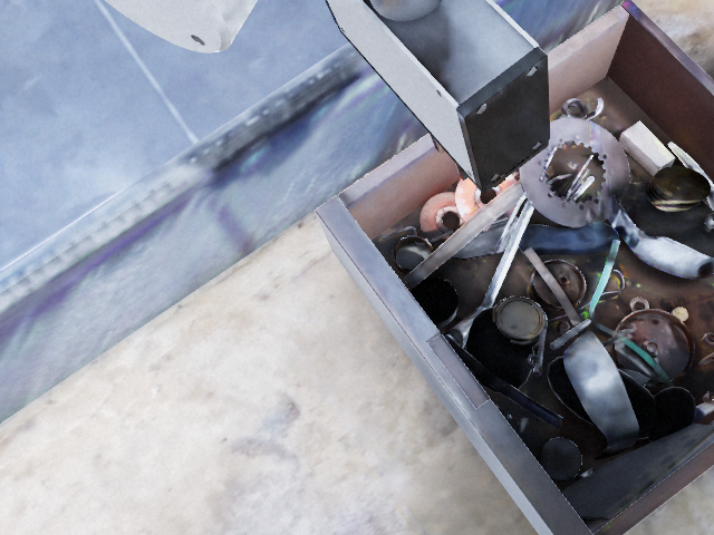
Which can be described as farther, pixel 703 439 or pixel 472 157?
pixel 703 439

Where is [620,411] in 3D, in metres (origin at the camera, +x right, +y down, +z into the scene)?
(0.191, 0.104, 0.526)

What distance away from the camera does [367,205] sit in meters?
0.567

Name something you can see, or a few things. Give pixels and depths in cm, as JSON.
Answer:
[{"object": "curved metal shell", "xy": [685, 239], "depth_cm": 57.5}, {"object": "long flat metal bar", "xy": [484, 217], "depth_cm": 60.8}, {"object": "steel clutch plate", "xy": [561, 207], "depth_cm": 60.4}, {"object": "curved metal band", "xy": [596, 368], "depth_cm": 53.2}, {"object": "white rectangular block", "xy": [646, 151], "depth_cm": 60.6}]

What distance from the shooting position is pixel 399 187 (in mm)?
577

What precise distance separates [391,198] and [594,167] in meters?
0.186

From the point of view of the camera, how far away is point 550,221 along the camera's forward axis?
62.0 cm

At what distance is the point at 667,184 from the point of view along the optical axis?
0.586 m

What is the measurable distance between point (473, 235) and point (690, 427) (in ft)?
0.713

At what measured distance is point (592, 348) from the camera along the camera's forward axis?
1.773 ft

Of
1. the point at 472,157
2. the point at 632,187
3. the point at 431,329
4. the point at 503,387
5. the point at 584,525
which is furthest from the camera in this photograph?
the point at 632,187

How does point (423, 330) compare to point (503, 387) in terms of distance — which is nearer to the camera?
point (423, 330)

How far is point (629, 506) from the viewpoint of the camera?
466 mm

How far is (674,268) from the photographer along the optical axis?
56.8cm

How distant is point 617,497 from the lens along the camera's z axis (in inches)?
18.77

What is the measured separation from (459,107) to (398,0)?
54 mm

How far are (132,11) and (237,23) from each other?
0.125ft

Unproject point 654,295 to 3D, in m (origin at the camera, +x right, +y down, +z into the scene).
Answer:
(0.240, 0.023, 0.589)
